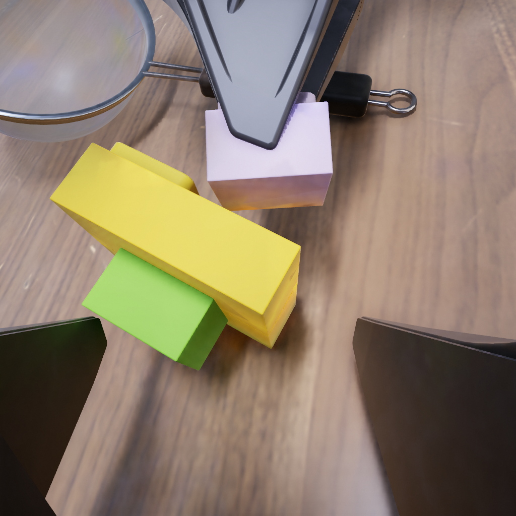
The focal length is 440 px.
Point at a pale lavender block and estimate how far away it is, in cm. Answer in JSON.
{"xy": [242, 174], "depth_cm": 11.0}
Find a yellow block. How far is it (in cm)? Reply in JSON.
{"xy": [120, 193], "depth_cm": 11.2}
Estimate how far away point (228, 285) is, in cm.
10.3
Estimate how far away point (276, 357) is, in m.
0.158
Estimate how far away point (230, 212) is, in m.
0.109
